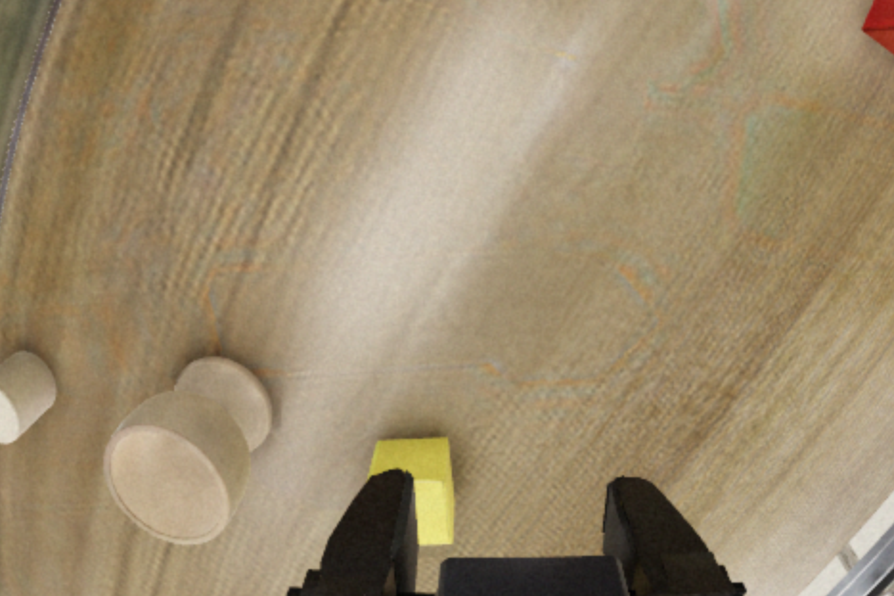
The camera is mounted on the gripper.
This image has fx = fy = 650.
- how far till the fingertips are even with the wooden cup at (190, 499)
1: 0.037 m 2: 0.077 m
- 1
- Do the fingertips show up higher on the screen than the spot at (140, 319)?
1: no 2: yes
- 1
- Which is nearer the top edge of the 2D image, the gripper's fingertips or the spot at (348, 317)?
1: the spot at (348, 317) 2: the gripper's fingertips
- 1
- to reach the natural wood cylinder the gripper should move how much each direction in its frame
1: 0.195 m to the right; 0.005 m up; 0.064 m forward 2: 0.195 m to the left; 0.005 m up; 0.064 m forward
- 2
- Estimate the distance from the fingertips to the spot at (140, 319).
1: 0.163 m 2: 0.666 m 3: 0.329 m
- 1
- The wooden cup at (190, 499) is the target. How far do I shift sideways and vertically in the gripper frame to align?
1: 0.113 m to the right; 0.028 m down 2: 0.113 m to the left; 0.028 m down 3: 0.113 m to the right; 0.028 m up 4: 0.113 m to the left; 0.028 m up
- 2
